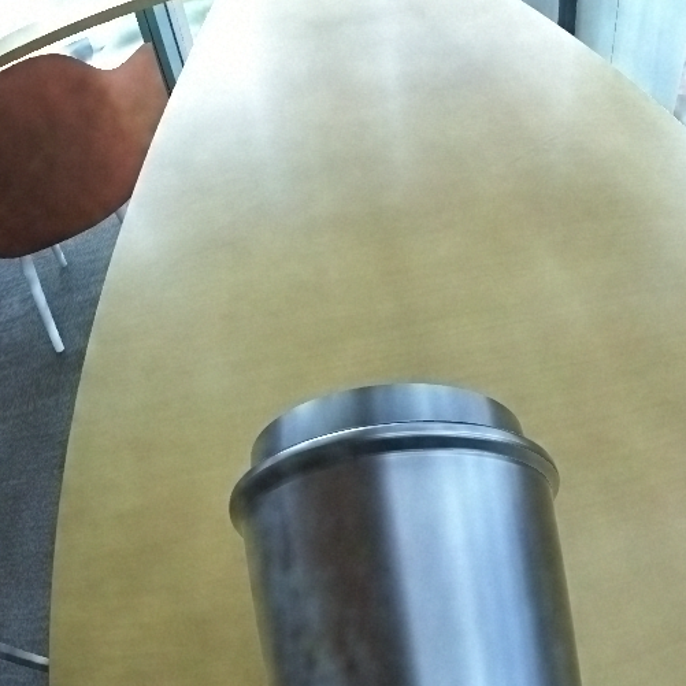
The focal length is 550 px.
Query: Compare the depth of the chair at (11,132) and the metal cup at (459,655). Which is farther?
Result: The chair sits farther back.
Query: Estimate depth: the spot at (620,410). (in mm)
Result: About 219 mm from the camera.
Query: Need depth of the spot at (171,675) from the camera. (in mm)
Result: It's 177 mm away.
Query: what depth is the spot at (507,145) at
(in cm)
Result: Depth: 37 cm.
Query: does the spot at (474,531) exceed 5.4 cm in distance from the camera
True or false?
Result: True.
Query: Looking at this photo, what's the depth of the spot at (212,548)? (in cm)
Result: Maybe 21 cm.
